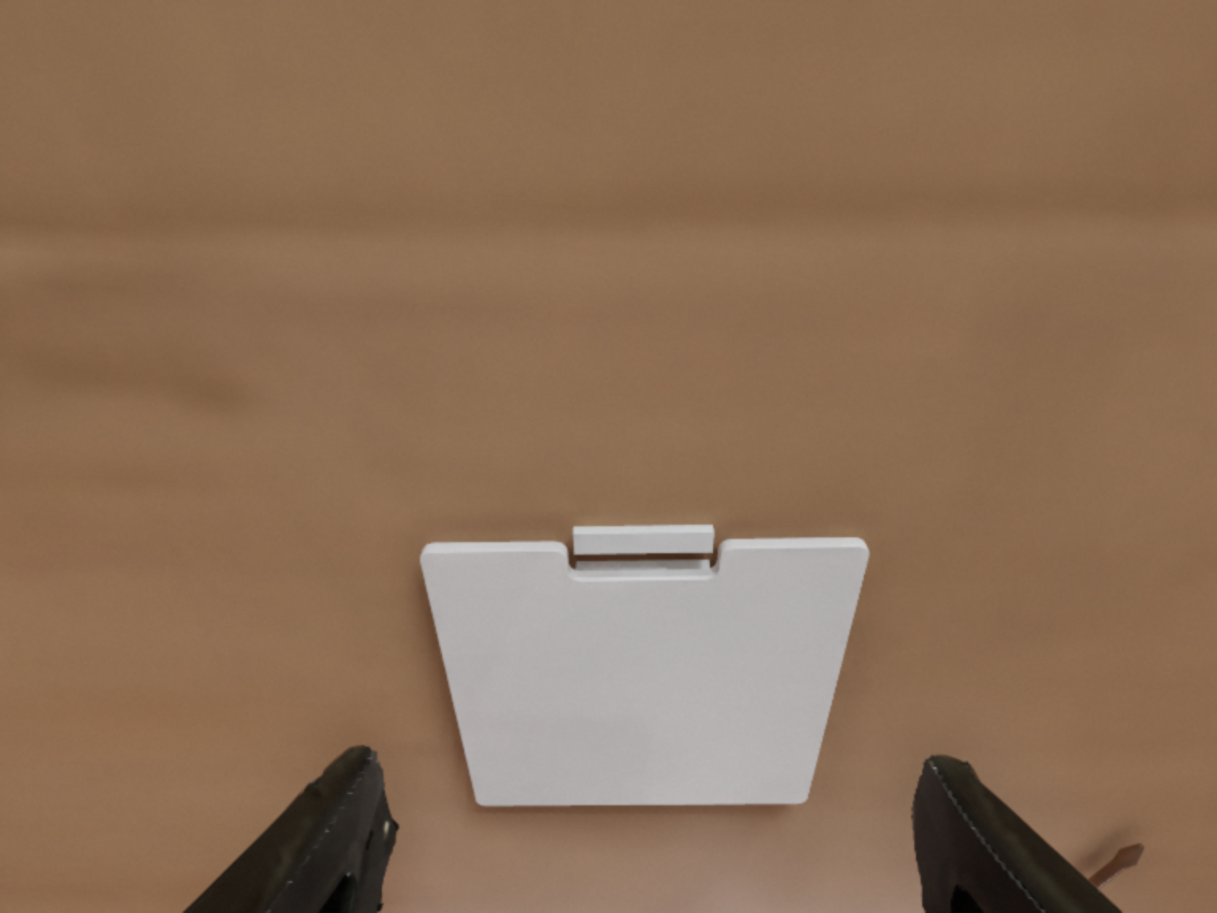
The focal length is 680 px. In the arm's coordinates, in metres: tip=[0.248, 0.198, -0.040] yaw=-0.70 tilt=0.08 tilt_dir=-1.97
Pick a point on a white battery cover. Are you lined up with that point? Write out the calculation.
White battery cover: pixel (636, 707)
Spot straight below the gripper: (643, 699)
Gap right in the image ~ -0.002 m
Gap up in the image ~ -0.002 m
Image right, in the arm's axes = (cos(yaw), sin(yaw)) = (cos(-0.70), sin(-0.70)) = (0.765, -0.644)
Image up, in the arm's axes = (-sin(yaw), cos(yaw)) = (0.644, 0.765)
Move = gap right * image right + gap up * image up = -0.002 * (0.765, -0.644) + (-0.002) * (0.644, 0.765) = (-0.003, 0.000) m
Target = tip + move = (0.248, 0.198) + (-0.003, 0.000) = (0.245, 0.198) m
Length of the move = sqrt((-0.003)**2 + 0.000**2) = 0.003 m
Lined up (within 0.02 m)? 0.003 < 0.02, so yes
